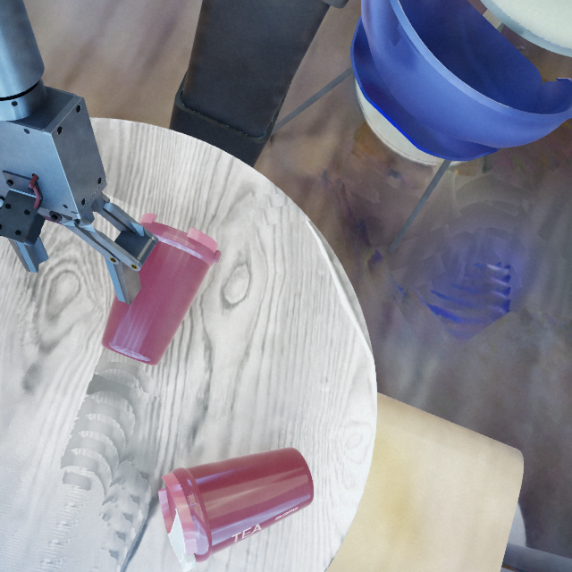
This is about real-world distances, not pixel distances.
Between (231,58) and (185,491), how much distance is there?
56.6cm

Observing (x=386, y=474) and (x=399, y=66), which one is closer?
(x=386, y=474)

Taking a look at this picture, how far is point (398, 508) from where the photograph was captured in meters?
1.042

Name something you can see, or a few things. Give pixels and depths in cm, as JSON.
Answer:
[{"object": "red cup", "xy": [239, 503], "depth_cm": 61.2}, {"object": "blue chair", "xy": [456, 60], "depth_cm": 168.5}]

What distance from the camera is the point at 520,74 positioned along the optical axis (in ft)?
5.673

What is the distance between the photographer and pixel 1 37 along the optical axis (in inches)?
15.03

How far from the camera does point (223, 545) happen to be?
613mm

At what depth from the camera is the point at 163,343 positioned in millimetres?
651

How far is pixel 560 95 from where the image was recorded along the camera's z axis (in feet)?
5.403

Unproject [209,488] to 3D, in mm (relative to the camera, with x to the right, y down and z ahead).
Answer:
(-70, 184, 609)

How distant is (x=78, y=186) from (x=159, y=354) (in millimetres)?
230

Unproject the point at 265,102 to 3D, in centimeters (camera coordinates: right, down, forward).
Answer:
(-2.9, -26.4, 96.2)

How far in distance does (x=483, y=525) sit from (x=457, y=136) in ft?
2.662

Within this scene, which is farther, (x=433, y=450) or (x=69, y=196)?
(x=433, y=450)

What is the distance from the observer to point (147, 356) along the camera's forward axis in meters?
0.642

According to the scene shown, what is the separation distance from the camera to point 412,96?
4.441ft

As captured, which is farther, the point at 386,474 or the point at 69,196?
the point at 386,474

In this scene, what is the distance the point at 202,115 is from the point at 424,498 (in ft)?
2.285
